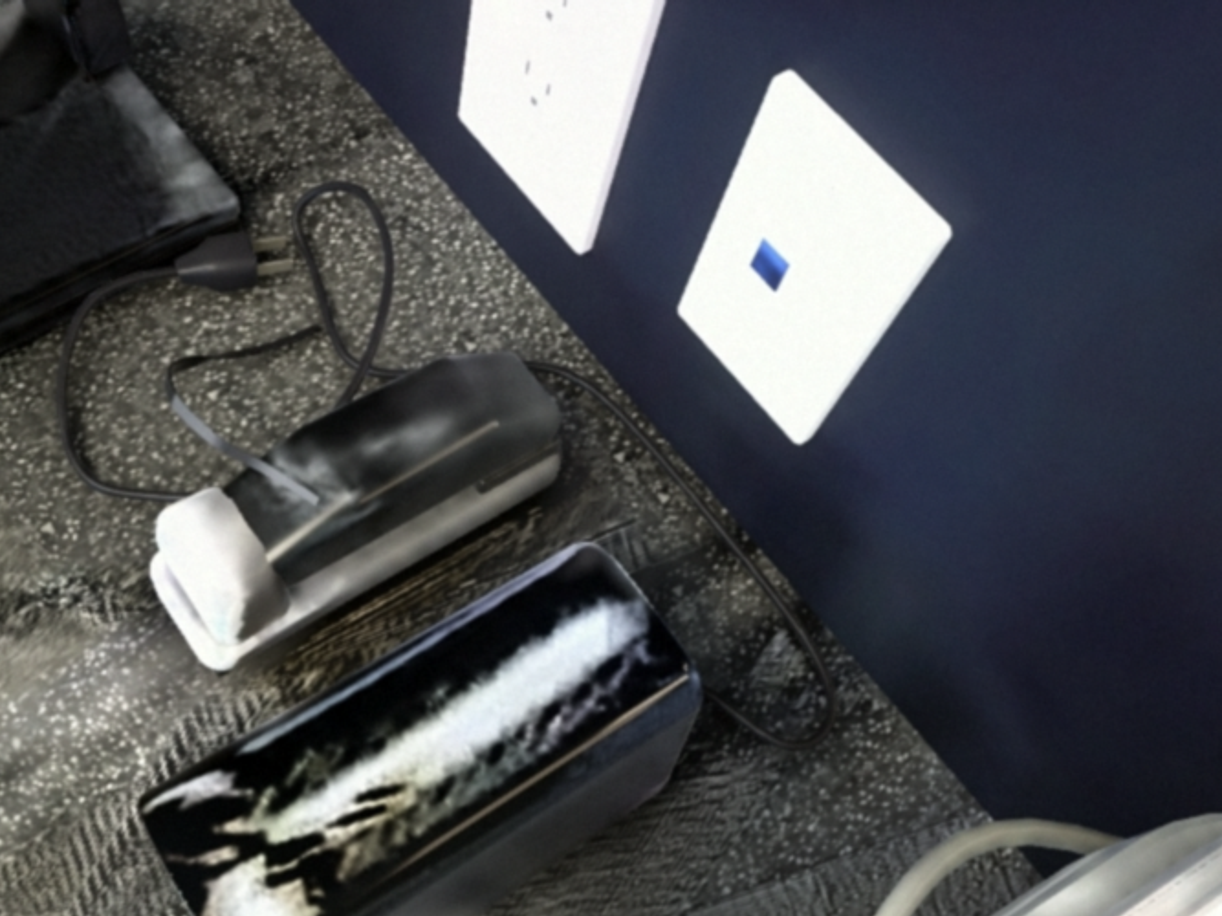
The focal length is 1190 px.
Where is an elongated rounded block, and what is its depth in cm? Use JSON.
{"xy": [226, 601], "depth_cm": 40.2}
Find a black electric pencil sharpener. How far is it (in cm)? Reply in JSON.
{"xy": [339, 805], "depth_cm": 33.8}
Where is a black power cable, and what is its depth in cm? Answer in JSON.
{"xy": [229, 266], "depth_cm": 50.5}
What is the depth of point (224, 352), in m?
0.510
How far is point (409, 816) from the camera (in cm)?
33.9
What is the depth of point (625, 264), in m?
0.470
